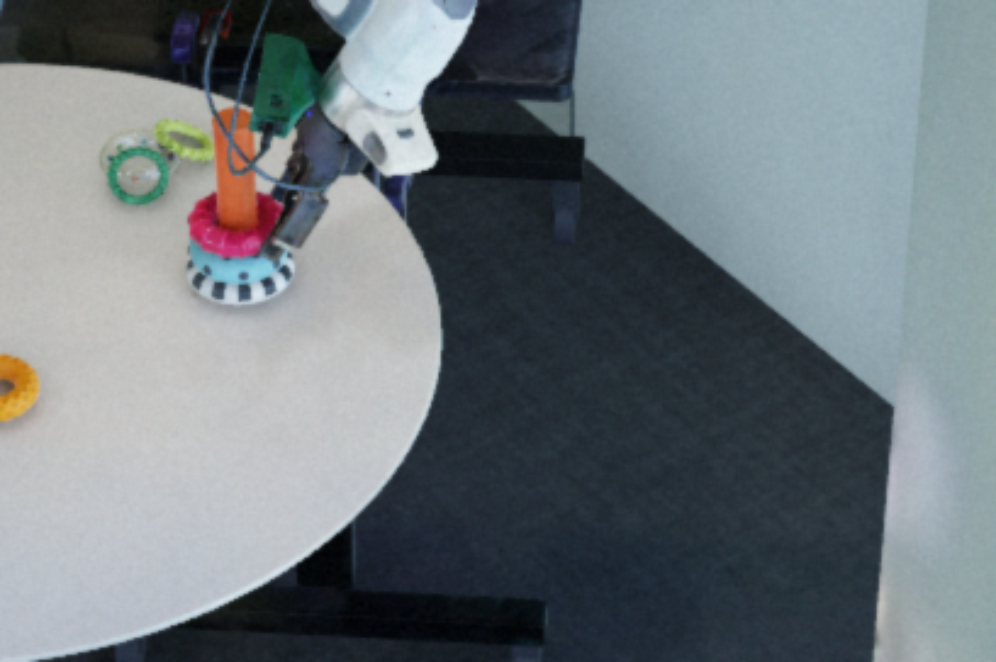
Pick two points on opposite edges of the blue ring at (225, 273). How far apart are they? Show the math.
Actual size ≈ 8.2 cm
Edge pixels: (192, 259), (276, 270)
Size in the image = sqrt((276 - 192)^2 + (270 - 259)^2) = 85 px
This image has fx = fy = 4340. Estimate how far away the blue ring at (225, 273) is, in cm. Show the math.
Distance from the camera = focal length * actual size / size in the image = 4340 * 8.2 / 85 = 418.7 cm
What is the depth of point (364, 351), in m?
4.176
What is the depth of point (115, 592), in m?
3.917
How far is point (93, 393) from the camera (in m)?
4.136
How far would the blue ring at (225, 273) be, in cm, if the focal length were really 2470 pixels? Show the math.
Distance from the camera = focal length * actual size / size in the image = 2470 * 8.2 / 85 = 238.3 cm
